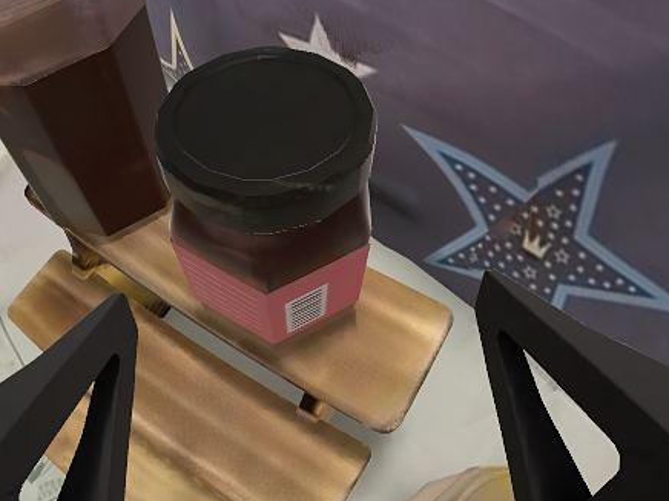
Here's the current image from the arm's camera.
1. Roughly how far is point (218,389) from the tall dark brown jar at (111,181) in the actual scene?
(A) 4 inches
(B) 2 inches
A
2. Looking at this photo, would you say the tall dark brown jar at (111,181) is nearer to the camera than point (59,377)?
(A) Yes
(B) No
B
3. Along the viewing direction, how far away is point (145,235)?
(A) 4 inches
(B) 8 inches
B
